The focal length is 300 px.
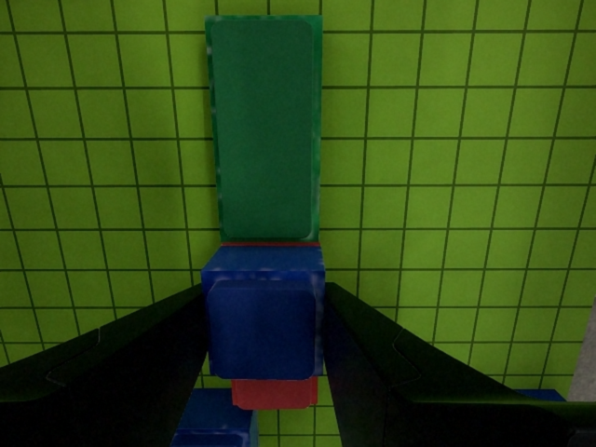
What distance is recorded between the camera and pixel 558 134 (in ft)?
0.333

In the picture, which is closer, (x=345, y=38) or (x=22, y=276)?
(x=345, y=38)

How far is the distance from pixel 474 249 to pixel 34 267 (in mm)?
167

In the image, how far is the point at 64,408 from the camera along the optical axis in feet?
0.123

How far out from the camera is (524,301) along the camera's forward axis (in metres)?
0.117

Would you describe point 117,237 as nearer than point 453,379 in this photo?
No

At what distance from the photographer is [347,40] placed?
9.4 centimetres

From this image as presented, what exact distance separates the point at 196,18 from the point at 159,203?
0.061 metres

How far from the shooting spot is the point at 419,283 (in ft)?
0.379

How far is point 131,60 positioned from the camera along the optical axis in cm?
9.6

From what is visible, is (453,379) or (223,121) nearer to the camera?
(453,379)

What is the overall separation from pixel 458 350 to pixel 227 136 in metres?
0.122

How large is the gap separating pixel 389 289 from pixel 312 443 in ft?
0.271

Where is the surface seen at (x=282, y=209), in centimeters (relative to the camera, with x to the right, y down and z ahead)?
(-0.5, -0.4, 8.8)

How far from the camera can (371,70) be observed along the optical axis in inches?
3.80

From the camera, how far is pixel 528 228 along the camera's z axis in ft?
0.360

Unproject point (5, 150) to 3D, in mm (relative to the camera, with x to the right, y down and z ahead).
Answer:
(-101, -25, 103)

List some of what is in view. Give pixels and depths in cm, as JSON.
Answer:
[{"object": "green toy brick", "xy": [267, 153], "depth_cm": 8.4}, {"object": "blue toy brick", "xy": [261, 304], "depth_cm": 7.3}]
